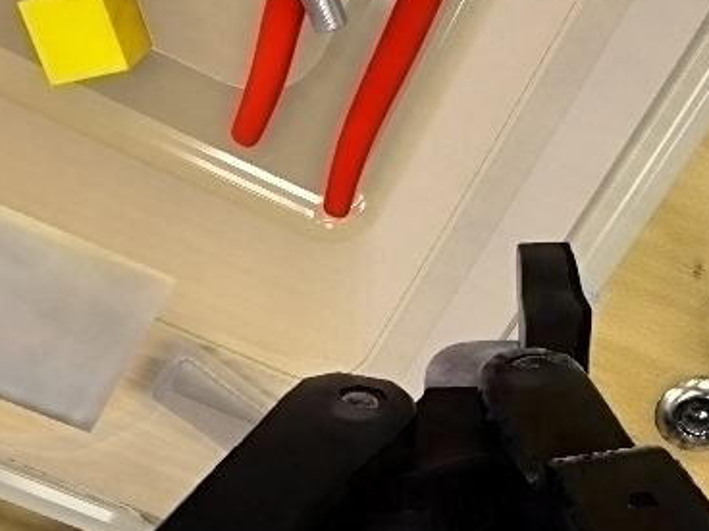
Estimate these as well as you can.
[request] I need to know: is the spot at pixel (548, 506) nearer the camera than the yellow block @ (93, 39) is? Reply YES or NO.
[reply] YES
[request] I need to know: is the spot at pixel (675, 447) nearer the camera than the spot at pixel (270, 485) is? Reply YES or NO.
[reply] NO
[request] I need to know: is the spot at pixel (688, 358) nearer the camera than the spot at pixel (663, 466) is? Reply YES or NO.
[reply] NO
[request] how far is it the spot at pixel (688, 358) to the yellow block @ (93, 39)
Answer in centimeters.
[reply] 22.0 cm
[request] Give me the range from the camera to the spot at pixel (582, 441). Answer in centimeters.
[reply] 10.7 cm
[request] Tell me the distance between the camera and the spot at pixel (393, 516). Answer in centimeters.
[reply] 11.9 cm
